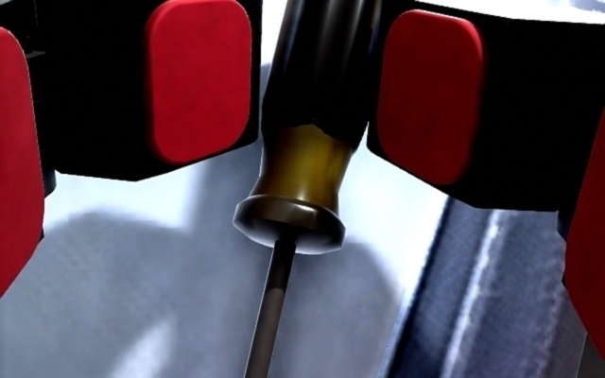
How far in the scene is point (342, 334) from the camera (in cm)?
17.1

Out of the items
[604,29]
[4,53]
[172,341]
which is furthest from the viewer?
[172,341]

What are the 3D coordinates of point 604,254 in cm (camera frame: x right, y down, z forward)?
(4.0, 0.9, 7.7)

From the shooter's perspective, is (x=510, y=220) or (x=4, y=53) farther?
(x=510, y=220)

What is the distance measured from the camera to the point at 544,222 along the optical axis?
0.183 m

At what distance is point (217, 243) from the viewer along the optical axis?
0.180m

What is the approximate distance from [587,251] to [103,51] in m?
0.090

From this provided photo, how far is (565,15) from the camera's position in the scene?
0.115 metres

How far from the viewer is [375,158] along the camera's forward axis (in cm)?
19.0

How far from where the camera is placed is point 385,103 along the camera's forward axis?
0.136 meters

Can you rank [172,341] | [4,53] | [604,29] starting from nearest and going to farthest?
[4,53], [604,29], [172,341]

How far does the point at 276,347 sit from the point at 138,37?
0.321 feet

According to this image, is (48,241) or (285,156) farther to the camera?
(48,241)

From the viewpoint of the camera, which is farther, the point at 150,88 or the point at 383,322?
the point at 383,322

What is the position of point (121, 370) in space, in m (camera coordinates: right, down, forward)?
(-0.052, 0.052, 0.168)

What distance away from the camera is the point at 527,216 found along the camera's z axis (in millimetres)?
184

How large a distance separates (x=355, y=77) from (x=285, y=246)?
44mm

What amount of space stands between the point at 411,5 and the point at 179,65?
5.1 cm

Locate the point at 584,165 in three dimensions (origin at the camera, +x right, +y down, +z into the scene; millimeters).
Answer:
(52, -4, 107)

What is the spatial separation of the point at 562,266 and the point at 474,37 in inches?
3.87

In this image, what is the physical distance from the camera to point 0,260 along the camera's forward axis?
7.8cm

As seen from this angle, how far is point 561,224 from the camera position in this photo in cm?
11.4

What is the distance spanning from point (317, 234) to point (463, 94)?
0.044 meters
